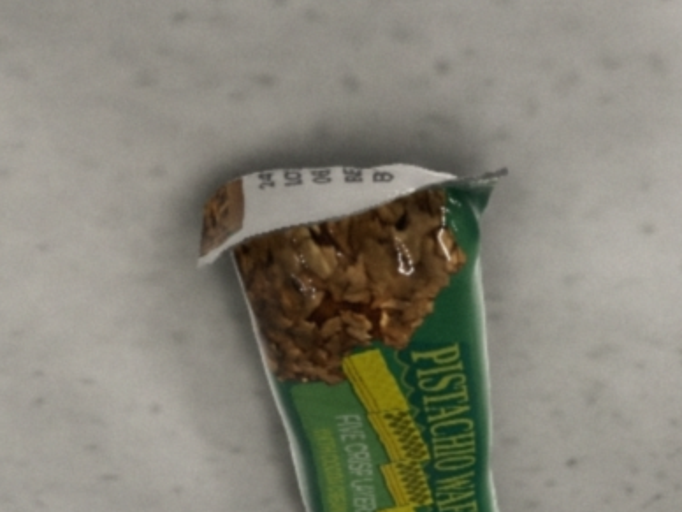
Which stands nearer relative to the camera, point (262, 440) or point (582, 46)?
point (582, 46)

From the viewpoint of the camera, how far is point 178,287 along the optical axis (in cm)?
26.6

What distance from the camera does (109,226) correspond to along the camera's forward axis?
0.254 metres

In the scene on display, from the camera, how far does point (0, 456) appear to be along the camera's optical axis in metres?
0.301

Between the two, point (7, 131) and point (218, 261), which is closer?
point (7, 131)

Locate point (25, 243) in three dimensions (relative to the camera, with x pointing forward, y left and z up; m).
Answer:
(0.257, 0.057, 0.002)

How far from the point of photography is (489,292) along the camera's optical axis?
27.0cm

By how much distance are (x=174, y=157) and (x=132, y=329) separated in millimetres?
45

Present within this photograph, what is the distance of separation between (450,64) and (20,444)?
0.130 metres

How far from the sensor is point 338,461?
268 mm

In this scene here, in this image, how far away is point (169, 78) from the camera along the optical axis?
23.1cm

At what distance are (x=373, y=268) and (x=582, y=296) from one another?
5.6 centimetres

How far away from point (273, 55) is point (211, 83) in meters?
0.012

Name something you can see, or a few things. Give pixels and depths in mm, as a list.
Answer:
- green packet [366, 336]: 242 mm

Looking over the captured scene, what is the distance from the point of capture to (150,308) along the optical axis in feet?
0.885

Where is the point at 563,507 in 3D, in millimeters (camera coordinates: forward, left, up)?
(321, -52, -59)

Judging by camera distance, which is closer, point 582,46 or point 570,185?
point 582,46

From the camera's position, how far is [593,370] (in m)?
0.287
